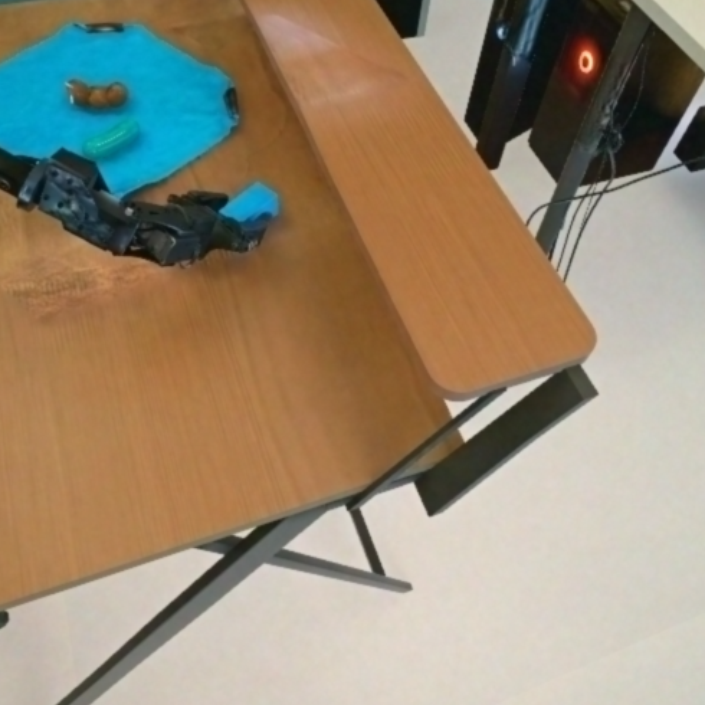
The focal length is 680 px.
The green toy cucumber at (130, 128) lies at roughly 0.791 m from the camera.
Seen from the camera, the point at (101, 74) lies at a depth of 0.873 m.
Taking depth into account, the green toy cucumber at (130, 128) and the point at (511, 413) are 0.546 m apart.
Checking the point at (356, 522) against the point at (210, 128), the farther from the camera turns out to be the point at (356, 522).
